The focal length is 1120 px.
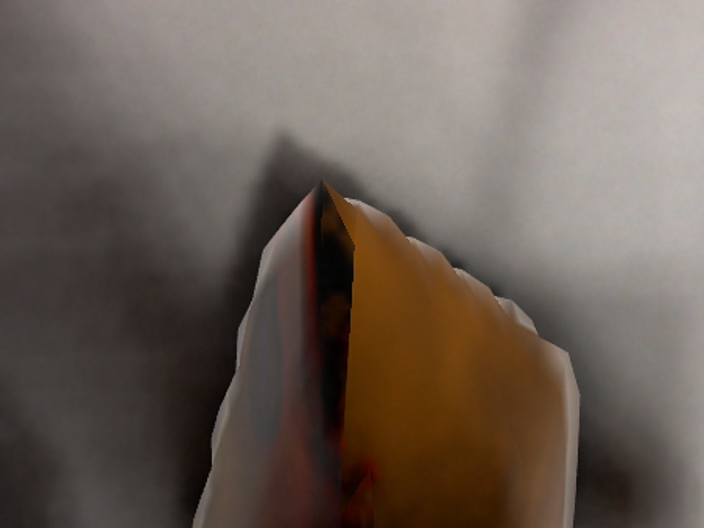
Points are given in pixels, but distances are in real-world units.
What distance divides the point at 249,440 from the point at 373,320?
0.066 ft

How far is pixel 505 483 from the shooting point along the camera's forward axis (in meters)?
0.089

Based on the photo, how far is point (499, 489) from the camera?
88 mm

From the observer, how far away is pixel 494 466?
0.285ft

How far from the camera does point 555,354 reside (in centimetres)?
10.0

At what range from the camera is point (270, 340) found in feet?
0.302

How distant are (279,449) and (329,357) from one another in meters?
0.011

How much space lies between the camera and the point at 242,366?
100 mm

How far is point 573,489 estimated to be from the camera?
111mm

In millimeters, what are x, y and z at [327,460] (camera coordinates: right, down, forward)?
(-2, 14, 78)

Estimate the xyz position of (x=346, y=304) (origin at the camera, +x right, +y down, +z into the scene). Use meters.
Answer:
(0.000, 0.003, 0.080)

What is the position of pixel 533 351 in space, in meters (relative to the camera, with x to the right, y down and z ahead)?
(0.016, 0.008, 0.097)

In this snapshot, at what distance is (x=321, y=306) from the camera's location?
81mm

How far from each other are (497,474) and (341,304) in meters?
0.020

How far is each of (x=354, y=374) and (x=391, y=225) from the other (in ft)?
0.049

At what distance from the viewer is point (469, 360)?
89mm
